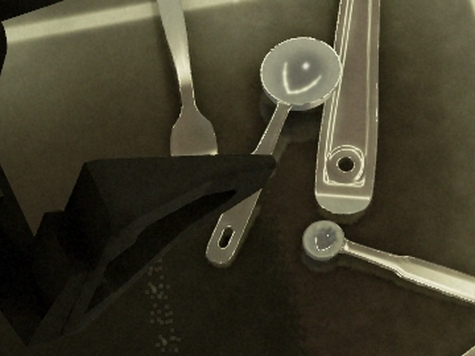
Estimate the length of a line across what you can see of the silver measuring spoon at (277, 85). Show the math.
True size ≈ 3.2 cm
Endpoints: (260, 68), (301, 110)
Apparent size = sqrt((301 - 260)^2 + (110 - 68)^2) = 59 px
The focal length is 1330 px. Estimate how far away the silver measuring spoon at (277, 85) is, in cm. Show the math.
Distance from the camera = focal length * true size / apparent size = 1330 * 3.2 / 59 = 72.1 cm
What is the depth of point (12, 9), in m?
0.438
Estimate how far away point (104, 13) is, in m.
0.721
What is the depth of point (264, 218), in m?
0.680
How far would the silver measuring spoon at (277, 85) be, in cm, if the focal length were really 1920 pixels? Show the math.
Distance from the camera = focal length * true size / apparent size = 1920 * 3.2 / 59 = 104.1 cm
